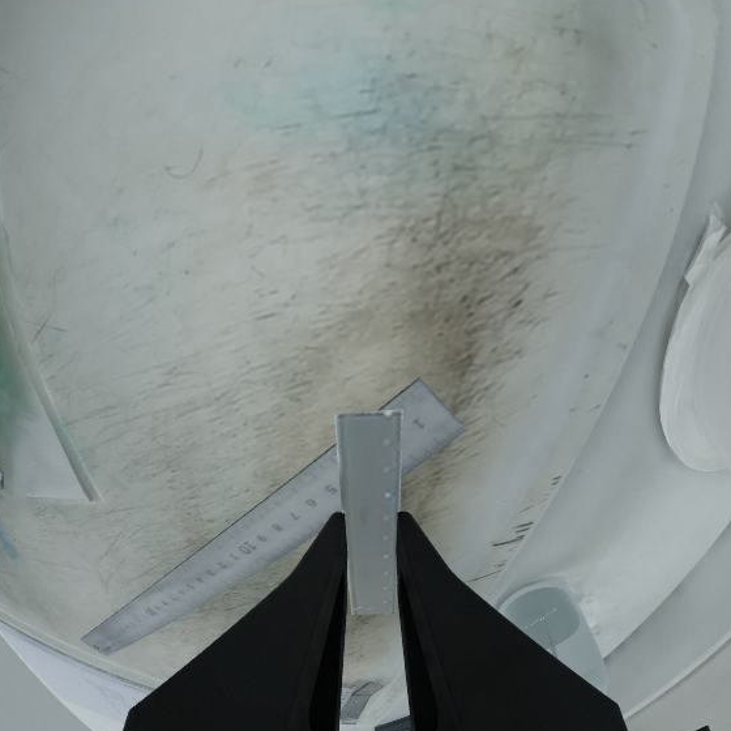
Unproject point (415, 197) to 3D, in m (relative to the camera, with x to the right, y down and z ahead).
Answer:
(0.013, -0.045, 0.103)

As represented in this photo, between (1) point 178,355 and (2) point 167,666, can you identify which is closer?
(1) point 178,355

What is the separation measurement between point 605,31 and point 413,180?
80 millimetres

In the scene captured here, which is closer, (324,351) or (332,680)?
(332,680)

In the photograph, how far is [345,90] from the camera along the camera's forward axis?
9.1 centimetres

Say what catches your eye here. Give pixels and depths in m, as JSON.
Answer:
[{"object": "white printed paper", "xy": [65, 685], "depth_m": 0.283}, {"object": "grey metal strip", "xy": [370, 458], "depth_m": 0.092}, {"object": "steel ruler", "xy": [272, 537], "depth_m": 0.149}]

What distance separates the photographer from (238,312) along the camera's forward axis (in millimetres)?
115

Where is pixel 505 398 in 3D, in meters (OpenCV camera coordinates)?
(0.045, 0.011, 0.126)

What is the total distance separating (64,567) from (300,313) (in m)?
0.21

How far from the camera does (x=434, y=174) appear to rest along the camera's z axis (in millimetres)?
100

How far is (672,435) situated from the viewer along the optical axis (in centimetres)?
13.5

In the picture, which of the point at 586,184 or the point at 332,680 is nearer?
the point at 332,680

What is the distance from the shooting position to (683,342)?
12.3cm

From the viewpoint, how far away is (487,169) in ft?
0.32

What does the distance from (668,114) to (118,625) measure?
14.48 inches

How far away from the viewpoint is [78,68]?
8.2 cm

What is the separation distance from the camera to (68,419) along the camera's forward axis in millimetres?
130

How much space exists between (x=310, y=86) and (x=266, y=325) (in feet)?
0.23
